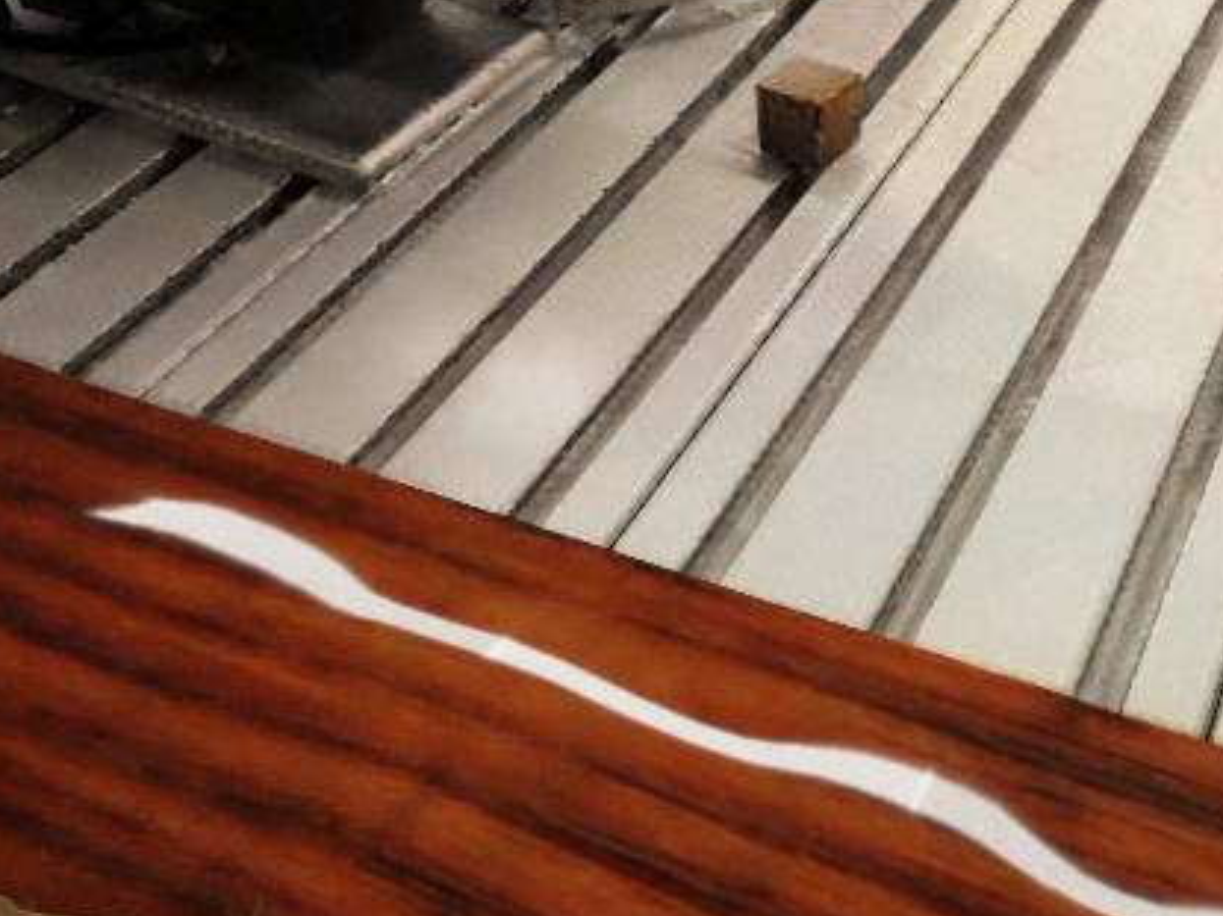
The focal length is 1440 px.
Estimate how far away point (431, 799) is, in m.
0.248
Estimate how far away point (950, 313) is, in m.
0.338
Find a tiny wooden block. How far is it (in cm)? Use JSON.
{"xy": [814, 119], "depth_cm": 36.7}
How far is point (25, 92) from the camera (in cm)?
41.5
